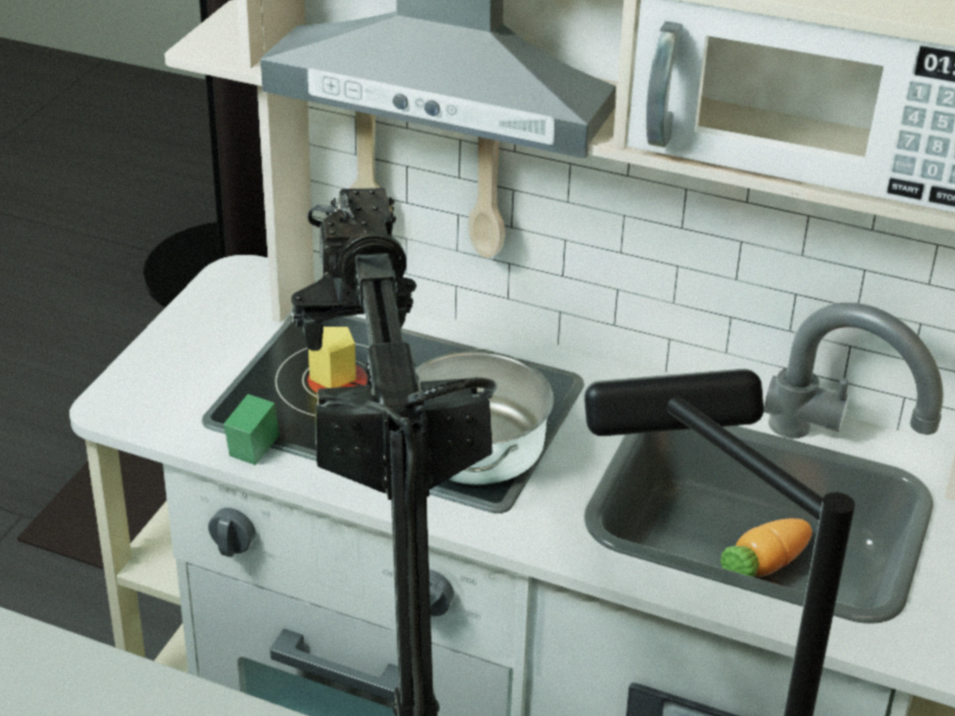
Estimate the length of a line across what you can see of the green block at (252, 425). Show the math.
Physical size ≈ 5.7 cm
Edge pixels: (230, 456), (272, 401)
Apparent size = √((272 - 230)² + (456 - 401)²) = 69 px
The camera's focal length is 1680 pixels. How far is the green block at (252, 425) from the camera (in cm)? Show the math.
Distance = focal length · physical size / apparent size = 1680 · 5.7 / 69 = 138.8 cm
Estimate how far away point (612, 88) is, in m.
1.27
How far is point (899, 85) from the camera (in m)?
1.12
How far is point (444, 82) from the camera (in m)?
1.27
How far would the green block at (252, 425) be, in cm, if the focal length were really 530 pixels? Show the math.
Distance = focal length · physical size / apparent size = 530 · 5.7 / 69 = 43.8 cm
